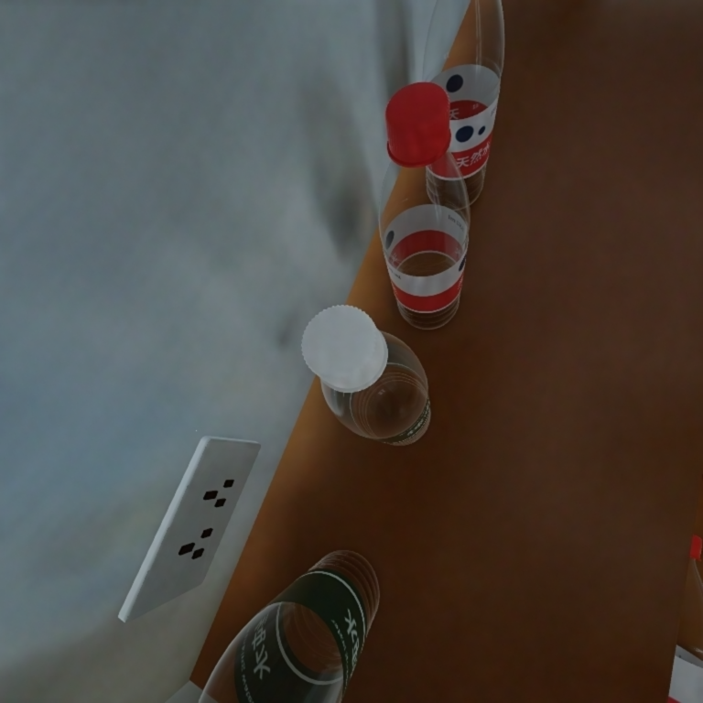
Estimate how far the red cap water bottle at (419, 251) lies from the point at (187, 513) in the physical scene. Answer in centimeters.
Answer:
Approx. 23.4 cm
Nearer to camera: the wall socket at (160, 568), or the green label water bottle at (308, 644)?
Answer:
The green label water bottle
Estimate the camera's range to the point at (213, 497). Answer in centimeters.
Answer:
Approx. 24.7 cm
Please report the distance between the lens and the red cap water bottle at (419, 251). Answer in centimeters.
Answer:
Approx. 21.9 cm
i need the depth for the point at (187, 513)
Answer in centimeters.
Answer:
Approx. 22.7 cm
